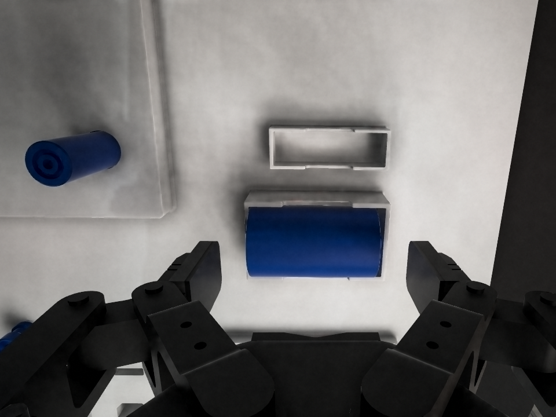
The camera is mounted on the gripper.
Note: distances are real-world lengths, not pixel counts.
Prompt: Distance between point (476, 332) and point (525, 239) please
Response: roughly 14.2 centimeters

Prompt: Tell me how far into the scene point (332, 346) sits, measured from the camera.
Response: roughly 8.4 centimeters

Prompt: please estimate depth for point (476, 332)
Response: roughly 7.9 centimeters

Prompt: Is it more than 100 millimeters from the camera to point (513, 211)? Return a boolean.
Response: true

